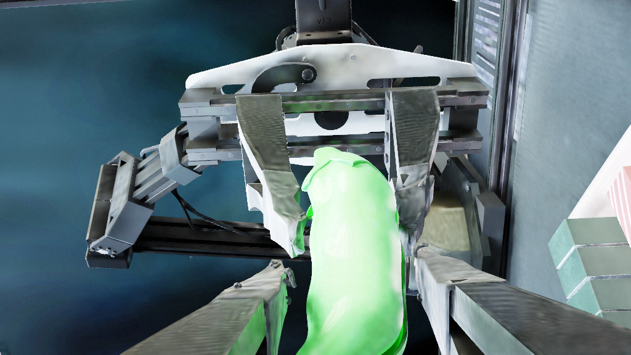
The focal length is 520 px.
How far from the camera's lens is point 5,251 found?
2.738ft

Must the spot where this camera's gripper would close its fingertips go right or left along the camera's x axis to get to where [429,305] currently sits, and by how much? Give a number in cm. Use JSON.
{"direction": "right", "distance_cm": 1.9}

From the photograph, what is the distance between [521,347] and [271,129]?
0.469ft

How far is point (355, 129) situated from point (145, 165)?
0.971ft

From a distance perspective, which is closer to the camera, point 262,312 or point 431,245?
point 262,312

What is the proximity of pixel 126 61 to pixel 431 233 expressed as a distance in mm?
467

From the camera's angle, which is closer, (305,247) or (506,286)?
(506,286)

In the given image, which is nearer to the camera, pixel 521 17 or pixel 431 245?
pixel 521 17

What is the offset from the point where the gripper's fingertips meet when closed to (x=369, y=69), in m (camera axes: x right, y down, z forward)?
(0.017, -0.080, 0.116)

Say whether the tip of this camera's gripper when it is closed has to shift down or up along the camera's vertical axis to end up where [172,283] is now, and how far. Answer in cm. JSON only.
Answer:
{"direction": "down", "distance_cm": 15.4}

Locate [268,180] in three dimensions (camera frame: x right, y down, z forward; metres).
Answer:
(-0.017, 0.001, 0.190)

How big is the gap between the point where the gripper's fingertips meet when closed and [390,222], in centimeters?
1.9

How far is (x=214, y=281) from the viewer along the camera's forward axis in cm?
88.0

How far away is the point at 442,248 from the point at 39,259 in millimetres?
646

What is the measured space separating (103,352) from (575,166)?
813mm

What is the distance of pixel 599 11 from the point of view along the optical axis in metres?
0.375

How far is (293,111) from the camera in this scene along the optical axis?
250mm

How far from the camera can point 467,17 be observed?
67.9 cm

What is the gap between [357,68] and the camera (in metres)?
0.263

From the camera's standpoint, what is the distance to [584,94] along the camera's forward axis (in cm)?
40.3

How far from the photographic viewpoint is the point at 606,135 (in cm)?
37.5

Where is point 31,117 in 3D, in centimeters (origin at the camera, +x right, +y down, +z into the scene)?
(-41.1, -8.7, 74.6)

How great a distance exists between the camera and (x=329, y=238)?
15.3cm

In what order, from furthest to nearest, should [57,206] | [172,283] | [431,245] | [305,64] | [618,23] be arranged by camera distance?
[172,283]
[57,206]
[431,245]
[618,23]
[305,64]

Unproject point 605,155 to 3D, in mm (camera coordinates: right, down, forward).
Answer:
(212, -16, 378)

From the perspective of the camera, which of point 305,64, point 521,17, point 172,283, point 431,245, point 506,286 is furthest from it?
point 172,283
